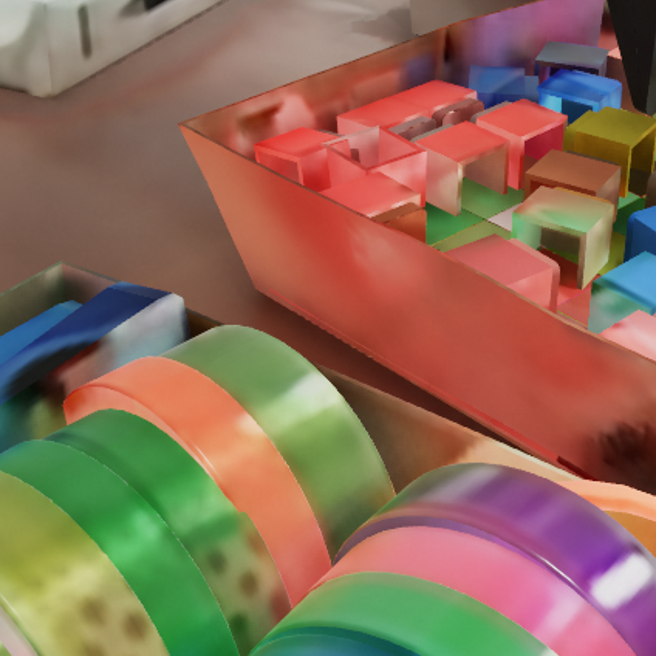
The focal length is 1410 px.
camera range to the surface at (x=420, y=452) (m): 0.192
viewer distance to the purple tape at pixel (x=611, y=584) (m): 0.152
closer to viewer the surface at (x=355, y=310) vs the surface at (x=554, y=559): surface at (x=554, y=559)
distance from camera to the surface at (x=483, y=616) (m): 0.143
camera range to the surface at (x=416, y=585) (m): 0.148
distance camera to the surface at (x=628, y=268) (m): 0.239
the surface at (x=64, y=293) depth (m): 0.232
